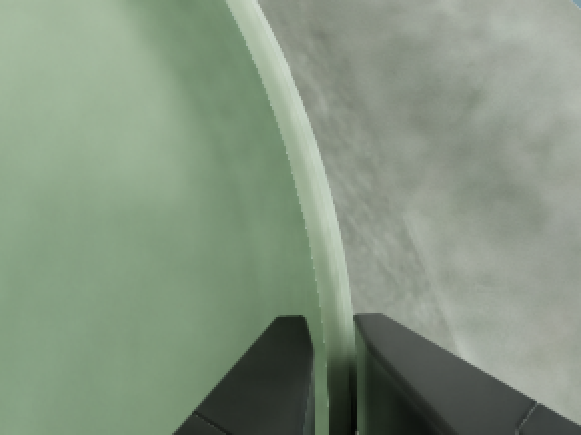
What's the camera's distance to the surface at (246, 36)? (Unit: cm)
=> 9.5 centimeters.
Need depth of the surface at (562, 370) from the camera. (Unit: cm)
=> 40.6 centimeters.
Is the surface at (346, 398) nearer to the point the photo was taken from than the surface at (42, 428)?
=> Yes.
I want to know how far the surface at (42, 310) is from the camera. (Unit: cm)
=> 15.8 centimeters.
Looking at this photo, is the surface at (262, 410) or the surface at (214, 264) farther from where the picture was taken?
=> The surface at (214, 264).
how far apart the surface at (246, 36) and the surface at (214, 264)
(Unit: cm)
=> 4.7 centimeters.
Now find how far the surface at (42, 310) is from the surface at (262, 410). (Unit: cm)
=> 9.6 centimeters.
